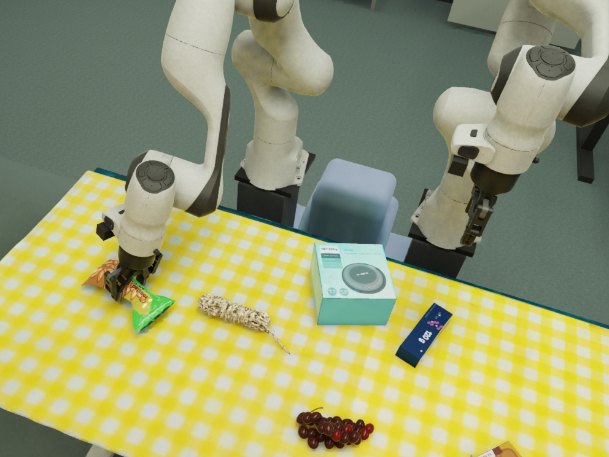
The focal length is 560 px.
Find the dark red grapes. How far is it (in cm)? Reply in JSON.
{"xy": [346, 430], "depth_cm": 103.9}
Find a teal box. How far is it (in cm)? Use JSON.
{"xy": [339, 280], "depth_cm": 120.2}
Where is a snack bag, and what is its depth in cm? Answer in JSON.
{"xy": [148, 310], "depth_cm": 117.7}
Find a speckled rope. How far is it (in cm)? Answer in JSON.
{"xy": [212, 304], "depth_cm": 120.2}
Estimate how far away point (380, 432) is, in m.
1.08
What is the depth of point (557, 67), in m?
0.78
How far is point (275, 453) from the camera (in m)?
1.04
